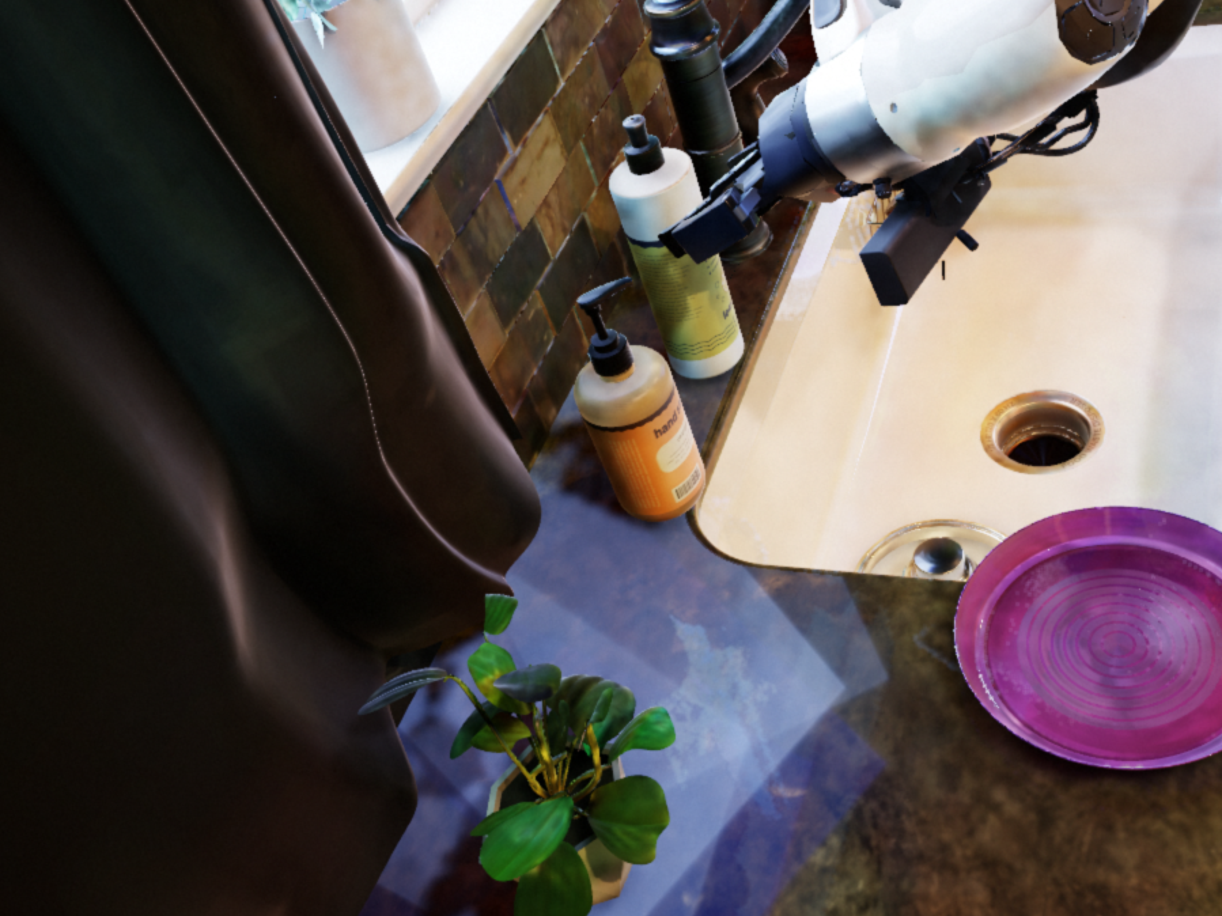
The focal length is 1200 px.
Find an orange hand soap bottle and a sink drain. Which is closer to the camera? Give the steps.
Orange hand soap bottle: at (627, 446), depth ~ 80.6 cm
Sink drain: at (1029, 446), depth ~ 120.3 cm
Comparison: 80.6 < 120.3
Closer to the camera: orange hand soap bottle
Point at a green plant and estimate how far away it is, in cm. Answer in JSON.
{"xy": [581, 809], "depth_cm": 62.4}
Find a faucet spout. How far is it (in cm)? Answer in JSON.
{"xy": [760, 46], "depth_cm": 95.7}
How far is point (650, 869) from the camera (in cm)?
68.6
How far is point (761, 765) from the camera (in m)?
0.71
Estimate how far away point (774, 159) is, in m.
0.74
